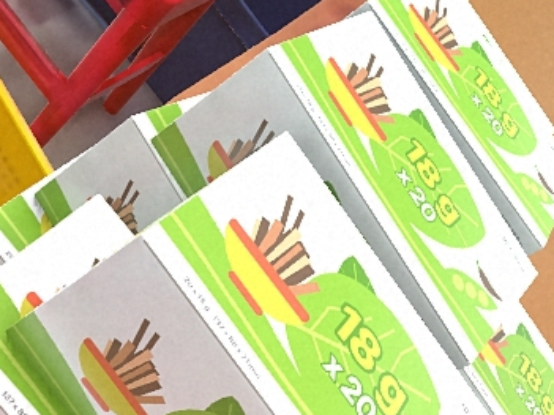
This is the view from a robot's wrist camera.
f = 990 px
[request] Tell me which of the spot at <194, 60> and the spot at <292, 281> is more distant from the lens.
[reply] The spot at <194, 60> is deeper.
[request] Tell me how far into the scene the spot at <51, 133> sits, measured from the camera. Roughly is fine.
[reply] Approximately 164 cm.
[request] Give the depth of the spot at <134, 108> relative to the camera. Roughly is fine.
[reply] It's roughly 200 cm from the lens.
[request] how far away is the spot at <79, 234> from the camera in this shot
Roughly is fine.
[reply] Close to 36 cm.
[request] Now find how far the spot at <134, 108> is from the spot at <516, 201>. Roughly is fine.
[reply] That's roughly 161 cm.
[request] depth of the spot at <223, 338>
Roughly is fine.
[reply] Around 28 cm.
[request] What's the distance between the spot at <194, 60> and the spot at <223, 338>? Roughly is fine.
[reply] Just about 174 cm.
